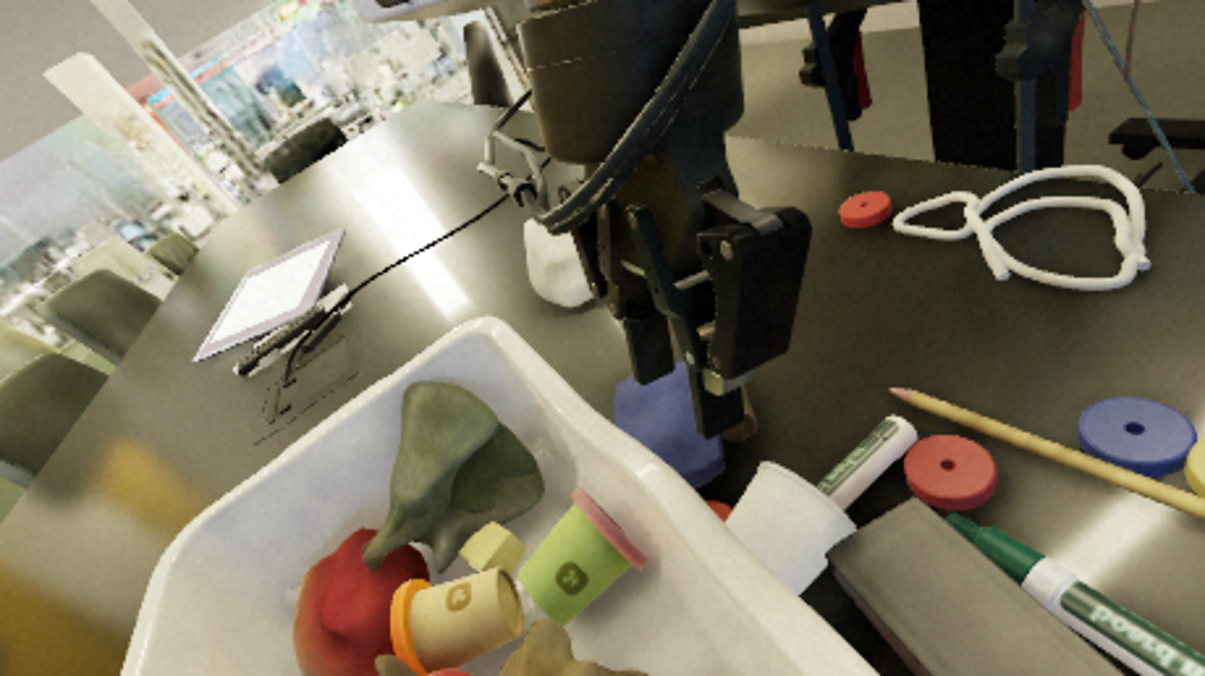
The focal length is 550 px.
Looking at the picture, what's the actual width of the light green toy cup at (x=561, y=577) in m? 0.048 m
